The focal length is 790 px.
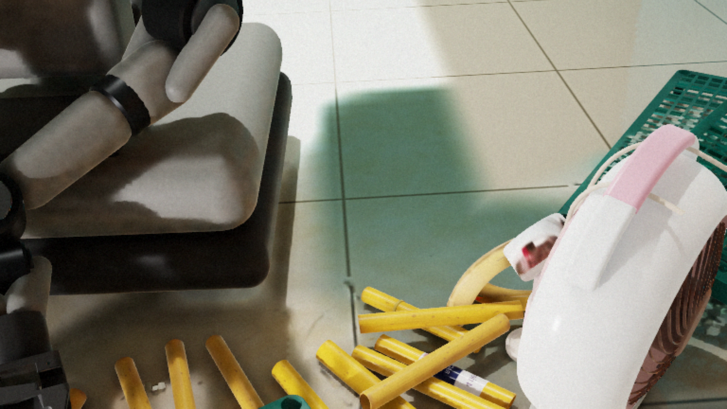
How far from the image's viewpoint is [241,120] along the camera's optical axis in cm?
88.2

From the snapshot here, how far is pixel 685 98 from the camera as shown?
4.130 ft

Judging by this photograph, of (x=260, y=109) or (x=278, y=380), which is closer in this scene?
(x=278, y=380)

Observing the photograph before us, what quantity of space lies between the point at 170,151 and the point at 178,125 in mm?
62

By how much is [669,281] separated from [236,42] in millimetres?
694

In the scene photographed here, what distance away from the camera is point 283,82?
46.74 inches

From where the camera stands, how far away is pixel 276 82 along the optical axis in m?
1.07

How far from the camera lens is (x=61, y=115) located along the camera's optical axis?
74.3 cm

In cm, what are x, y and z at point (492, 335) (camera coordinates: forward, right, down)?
(80.5, 13.2, 13.4)

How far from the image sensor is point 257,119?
2.986ft

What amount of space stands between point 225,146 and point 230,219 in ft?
0.25

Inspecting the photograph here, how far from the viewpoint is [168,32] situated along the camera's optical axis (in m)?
0.79

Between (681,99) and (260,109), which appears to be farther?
(681,99)

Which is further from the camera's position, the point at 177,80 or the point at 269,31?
the point at 269,31

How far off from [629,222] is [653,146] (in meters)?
0.07

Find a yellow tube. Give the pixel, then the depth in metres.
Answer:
(236, 378), 0.786 metres

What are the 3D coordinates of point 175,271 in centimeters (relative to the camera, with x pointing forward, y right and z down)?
(83.2, -19.9, 7.1)

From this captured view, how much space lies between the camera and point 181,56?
0.78 meters
